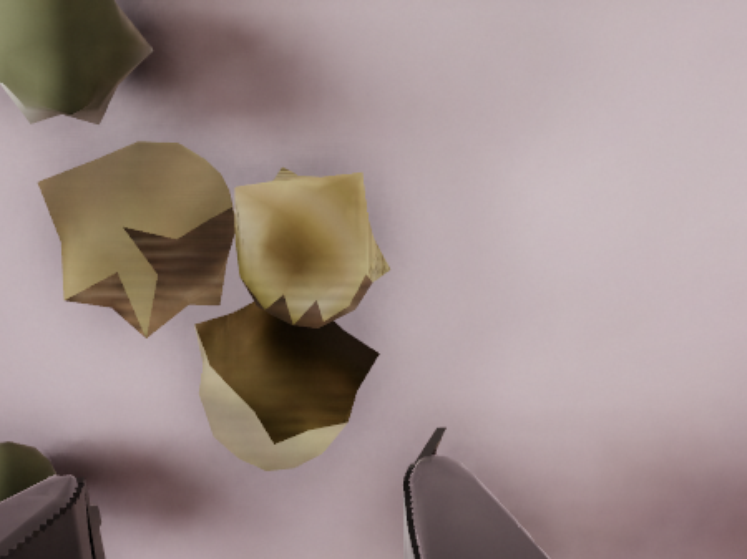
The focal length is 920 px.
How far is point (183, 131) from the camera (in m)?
0.080
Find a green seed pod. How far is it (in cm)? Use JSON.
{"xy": [67, 43], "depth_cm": 6.6}
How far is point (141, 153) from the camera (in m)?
0.073
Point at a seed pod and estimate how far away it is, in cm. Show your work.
Position in the image: (254, 360)
Edge pixels: (199, 350), (348, 419)
Span in the image = sqrt((348 - 199)^2 + (419 - 350)^2) = 164 px
True span: about 1.5 cm
Distance from the camera = focal length * true span / span in the image = 920 * 1.5 / 164 = 8.4 cm
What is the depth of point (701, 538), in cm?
10.0
